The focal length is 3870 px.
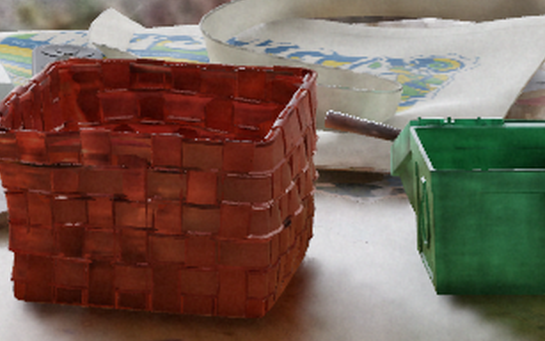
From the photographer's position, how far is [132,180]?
168.7cm

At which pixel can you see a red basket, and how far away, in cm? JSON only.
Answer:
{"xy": [150, 174], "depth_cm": 168.6}

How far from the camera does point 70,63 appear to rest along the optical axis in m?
1.808

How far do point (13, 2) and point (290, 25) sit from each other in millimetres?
1177

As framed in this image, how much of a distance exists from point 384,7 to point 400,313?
54.7cm

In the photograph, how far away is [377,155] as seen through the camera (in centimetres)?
193.1

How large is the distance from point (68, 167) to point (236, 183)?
0.243ft

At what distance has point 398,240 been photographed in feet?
6.002

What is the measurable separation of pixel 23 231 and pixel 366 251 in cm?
18.6

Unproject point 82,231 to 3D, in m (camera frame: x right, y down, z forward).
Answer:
(-0.083, 0.027, 1.702)

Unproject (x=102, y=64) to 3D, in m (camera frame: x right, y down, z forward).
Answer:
(-0.079, -0.049, 1.806)

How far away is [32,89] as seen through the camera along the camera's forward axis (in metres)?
1.763

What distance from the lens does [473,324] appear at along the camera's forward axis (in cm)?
171.1

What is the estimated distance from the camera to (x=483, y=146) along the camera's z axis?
5.910ft

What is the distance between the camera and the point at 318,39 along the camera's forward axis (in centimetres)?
217.5
